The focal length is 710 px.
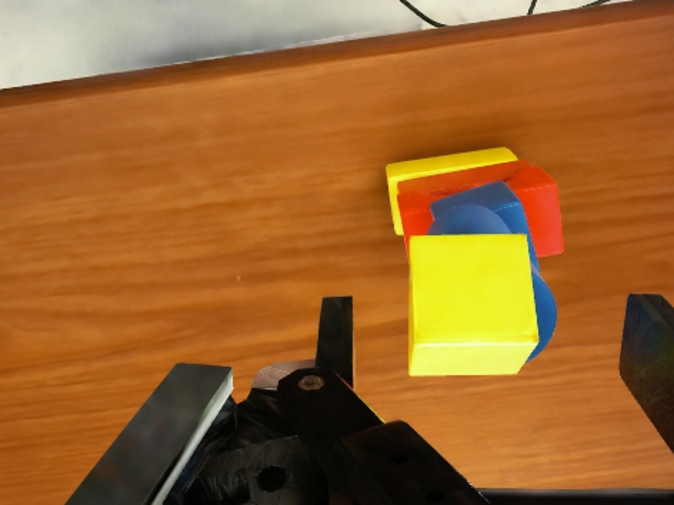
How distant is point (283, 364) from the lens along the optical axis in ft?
0.459

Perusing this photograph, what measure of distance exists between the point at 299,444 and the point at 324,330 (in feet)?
0.108

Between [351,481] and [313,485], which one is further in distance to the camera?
[313,485]

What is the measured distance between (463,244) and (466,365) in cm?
3.2

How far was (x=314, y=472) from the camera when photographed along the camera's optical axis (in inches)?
4.80

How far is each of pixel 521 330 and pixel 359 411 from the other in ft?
0.220

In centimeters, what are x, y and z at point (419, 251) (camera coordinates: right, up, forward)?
(2.0, 0.0, 17.6)

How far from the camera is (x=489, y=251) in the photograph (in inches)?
6.90

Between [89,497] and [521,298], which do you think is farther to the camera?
[521,298]

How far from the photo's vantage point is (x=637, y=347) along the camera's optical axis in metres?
0.156

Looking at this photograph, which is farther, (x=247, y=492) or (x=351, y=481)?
(x=247, y=492)

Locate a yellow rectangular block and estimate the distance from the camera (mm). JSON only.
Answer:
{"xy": [410, 171], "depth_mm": 332}

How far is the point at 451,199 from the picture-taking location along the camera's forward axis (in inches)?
10.38

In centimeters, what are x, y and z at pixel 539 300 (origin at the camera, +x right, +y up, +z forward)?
(5.2, -1.2, 18.4)

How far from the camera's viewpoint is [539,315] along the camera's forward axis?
18.6 cm

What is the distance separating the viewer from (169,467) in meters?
0.096

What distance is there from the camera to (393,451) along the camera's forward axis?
0.319ft
